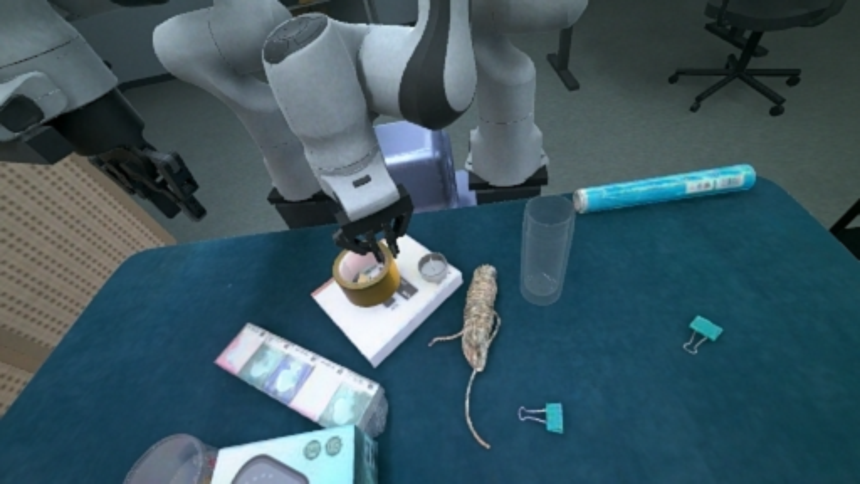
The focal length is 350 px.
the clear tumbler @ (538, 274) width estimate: 6.1 cm
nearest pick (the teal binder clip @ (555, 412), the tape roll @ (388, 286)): the teal binder clip
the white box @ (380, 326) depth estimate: 54.8 cm
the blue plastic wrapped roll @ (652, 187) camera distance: 63.1 cm
